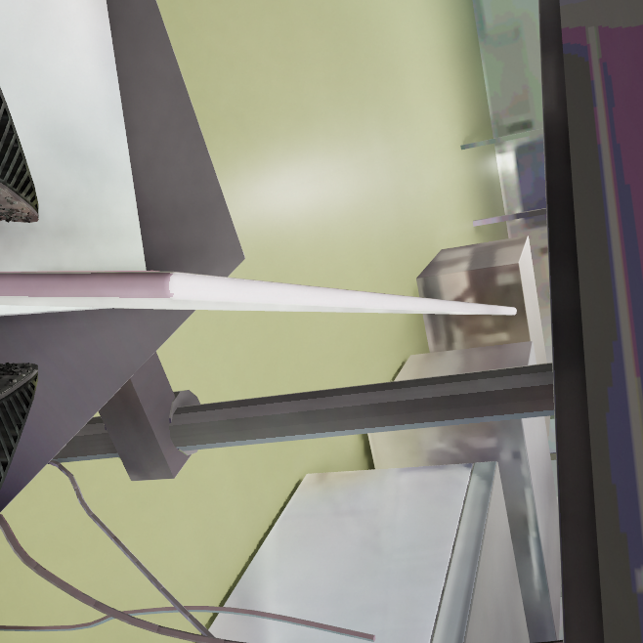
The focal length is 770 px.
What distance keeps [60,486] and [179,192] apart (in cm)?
128.4

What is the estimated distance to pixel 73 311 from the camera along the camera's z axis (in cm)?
49.0

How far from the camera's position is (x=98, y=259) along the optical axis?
0.50 metres

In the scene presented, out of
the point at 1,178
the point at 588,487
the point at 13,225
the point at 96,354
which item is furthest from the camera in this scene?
the point at 96,354

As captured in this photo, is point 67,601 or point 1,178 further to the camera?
point 67,601

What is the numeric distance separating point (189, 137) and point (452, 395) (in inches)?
12.49

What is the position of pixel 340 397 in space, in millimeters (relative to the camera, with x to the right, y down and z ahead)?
(13, 53, 538)

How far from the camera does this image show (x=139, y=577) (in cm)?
194.8

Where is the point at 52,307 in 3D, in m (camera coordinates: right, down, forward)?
(-0.159, -0.008, 0.457)

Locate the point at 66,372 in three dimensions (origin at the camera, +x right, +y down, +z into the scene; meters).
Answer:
(-0.157, 0.032, 0.477)

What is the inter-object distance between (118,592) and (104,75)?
1.60 meters

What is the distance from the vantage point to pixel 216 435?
1.865 feet

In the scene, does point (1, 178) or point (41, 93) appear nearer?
point (1, 178)

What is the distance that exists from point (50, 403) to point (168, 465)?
0.14 meters

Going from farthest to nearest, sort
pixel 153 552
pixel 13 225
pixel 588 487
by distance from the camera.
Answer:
1. pixel 153 552
2. pixel 13 225
3. pixel 588 487

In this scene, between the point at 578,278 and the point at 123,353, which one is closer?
the point at 578,278

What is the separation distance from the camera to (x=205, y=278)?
137 millimetres

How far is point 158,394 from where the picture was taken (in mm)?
574

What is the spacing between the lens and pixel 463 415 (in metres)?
0.51

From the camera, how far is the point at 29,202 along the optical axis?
0.18 meters

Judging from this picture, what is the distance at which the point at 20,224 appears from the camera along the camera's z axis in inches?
17.40

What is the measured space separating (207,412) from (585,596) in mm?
354

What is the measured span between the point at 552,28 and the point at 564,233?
0.594 ft
